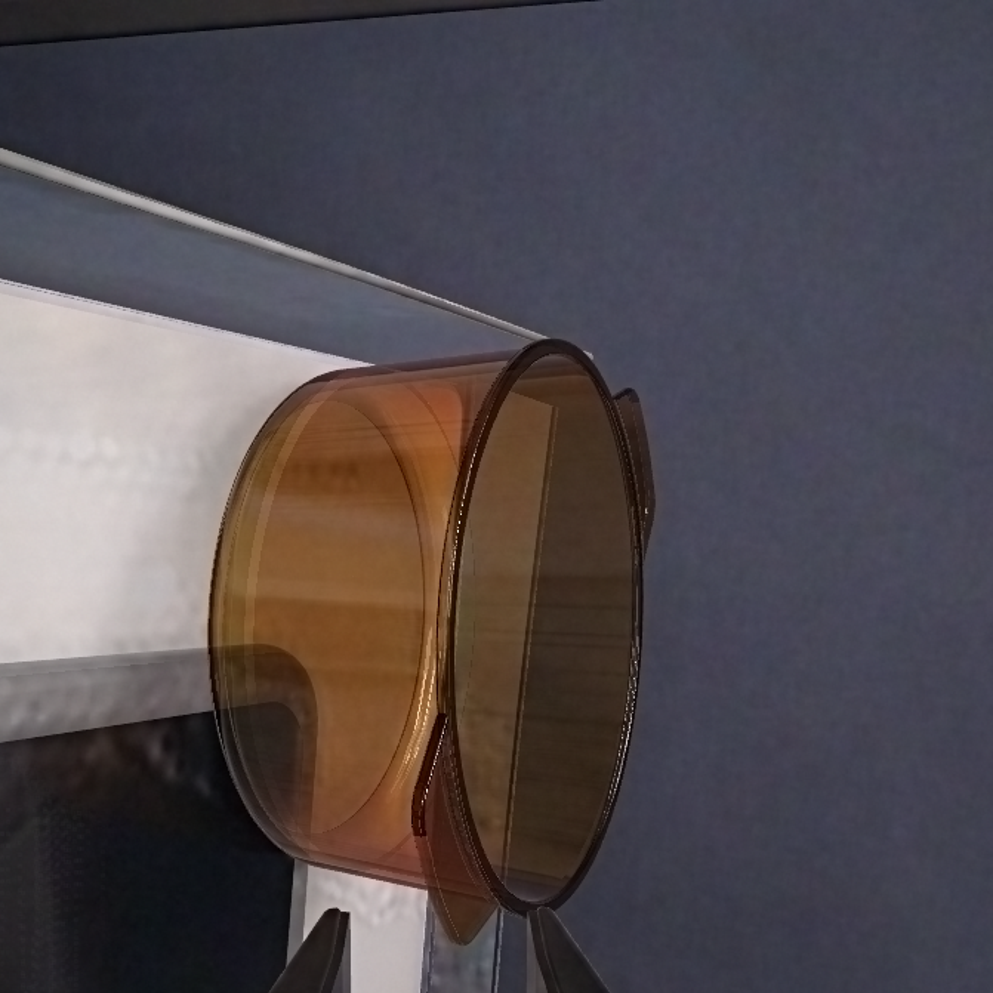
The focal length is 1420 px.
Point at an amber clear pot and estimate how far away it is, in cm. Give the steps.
Location: (397, 570)
Edge pixels: (401, 884), (450, 356)
Size in the image = √((450 - 401)² + (884 - 356)²) = 530 px
Actual size ≈ 7.3 cm
Depth = focal length · actual size / size in the image = 1420 · 7.3 / 530 = 19.6 cm
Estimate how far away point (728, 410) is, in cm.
40.2
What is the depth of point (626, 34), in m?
0.413
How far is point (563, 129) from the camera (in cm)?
42.1
